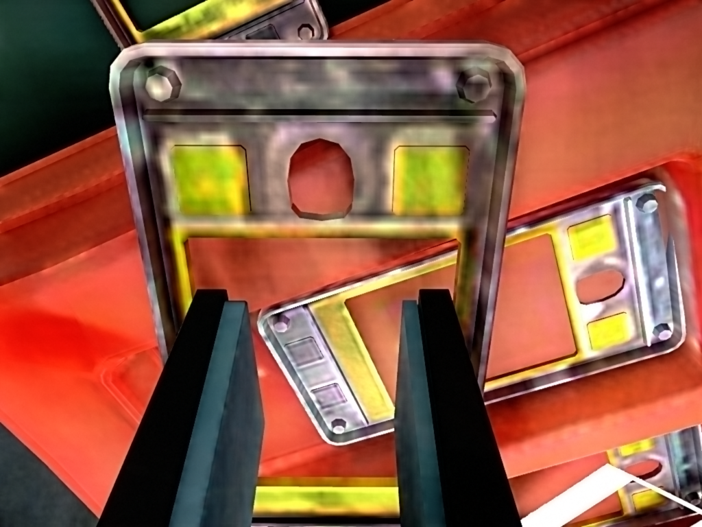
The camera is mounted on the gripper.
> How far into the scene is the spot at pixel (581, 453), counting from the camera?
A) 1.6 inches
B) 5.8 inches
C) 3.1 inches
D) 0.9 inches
B
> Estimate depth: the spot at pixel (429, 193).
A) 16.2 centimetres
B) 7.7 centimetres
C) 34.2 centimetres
B
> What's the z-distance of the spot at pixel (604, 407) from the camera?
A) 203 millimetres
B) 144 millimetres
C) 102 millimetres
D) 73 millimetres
B
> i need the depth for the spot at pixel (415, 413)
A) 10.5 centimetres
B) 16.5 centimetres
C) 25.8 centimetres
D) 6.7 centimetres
D
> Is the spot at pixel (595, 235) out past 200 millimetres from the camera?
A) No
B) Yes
A
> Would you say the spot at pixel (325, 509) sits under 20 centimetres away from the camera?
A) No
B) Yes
B
